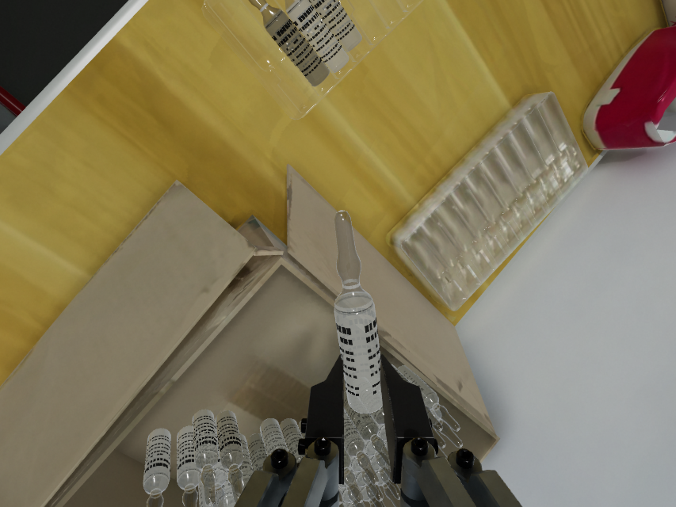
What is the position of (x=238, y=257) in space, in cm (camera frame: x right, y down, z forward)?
(-5.3, 0.2, 21.3)

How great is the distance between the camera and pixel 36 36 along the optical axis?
640 mm

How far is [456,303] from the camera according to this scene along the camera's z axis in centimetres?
39.3

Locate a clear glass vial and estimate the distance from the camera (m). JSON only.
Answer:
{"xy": [353, 312], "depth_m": 0.166}

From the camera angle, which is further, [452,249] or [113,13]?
[113,13]

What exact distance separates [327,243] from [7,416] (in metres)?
0.223

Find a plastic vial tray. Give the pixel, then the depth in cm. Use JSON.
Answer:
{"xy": [524, 181], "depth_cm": 38.7}

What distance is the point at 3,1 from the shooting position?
0.617 m

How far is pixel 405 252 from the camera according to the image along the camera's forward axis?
355 millimetres

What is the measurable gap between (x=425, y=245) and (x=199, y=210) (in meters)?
0.202

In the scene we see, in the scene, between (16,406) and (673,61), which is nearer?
(16,406)

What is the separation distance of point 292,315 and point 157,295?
144 millimetres

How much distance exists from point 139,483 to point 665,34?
64.5 centimetres

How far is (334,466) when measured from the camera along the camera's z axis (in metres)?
0.121

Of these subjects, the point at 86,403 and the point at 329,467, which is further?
the point at 86,403

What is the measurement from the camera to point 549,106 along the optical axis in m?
0.376

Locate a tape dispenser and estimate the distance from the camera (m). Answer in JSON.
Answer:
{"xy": [643, 98], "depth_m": 0.376}

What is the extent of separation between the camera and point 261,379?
0.362 m

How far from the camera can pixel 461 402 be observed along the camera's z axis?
0.311 m

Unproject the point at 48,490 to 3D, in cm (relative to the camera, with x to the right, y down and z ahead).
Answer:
(-14.3, 11.7, 20.1)
